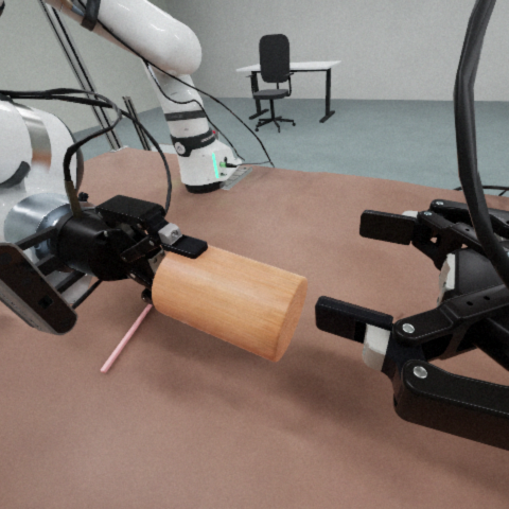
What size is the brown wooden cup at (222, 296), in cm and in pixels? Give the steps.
Actual size ≈ 13.7 cm
Edge pixels: (154, 274), (297, 322)
Apparent size = √((297 - 154)² + (322 - 274)²) = 151 px
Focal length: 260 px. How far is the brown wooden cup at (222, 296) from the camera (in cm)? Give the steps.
Distance from the camera = focal length × actual size / apparent size = 260 × 13.7 / 151 = 23.6 cm
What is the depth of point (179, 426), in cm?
33.7
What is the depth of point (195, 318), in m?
0.229
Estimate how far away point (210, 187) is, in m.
0.842
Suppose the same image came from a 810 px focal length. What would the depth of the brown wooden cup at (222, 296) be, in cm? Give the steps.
Distance from the camera = focal length × actual size / apparent size = 810 × 13.7 / 151 = 73.5 cm
